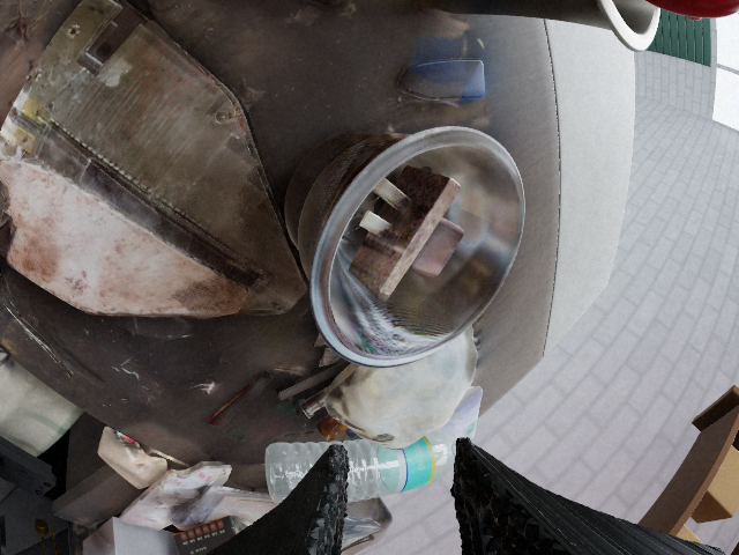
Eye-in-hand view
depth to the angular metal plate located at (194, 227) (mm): 168
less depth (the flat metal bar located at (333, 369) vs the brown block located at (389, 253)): brown block
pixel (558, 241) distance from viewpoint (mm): 437
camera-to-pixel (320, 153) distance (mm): 189
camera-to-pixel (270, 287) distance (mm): 213
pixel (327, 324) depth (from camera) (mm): 142
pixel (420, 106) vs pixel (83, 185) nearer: pixel (83, 185)
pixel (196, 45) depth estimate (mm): 130
